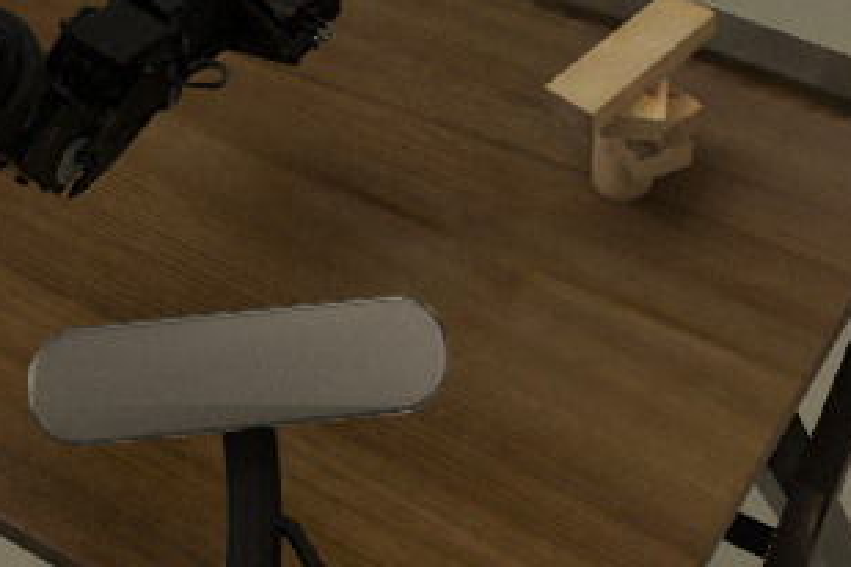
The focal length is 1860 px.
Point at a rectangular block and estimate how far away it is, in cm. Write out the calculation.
Pixel: (678, 26)
Endpoints: (610, 36), (652, 86)
Size in the image = sqrt((652 - 610)^2 + (86 - 36)^2) = 65 px
Actual size ≈ 3.2 cm
Depth = focal length * actual size / size in the image = 1860 * 3.2 / 65 = 91.6 cm
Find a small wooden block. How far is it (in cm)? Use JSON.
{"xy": [643, 116], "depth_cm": 85.8}
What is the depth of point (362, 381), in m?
0.394
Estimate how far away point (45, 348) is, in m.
0.395
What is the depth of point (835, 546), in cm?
112.6
